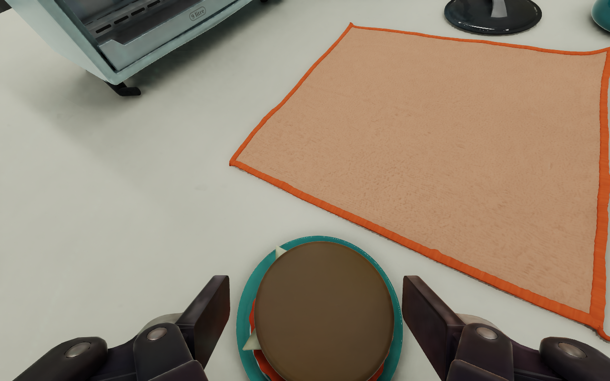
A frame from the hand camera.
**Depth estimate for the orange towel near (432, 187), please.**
Close to 7.7 inches.

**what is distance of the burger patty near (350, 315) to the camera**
4.6 inches.

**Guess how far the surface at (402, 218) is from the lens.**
Roughly 7.2 inches from the viewpoint.

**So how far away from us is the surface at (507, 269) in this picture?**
Approximately 6.2 inches.

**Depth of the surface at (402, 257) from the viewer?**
Approximately 6.7 inches.

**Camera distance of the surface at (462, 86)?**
Maybe 10.0 inches.

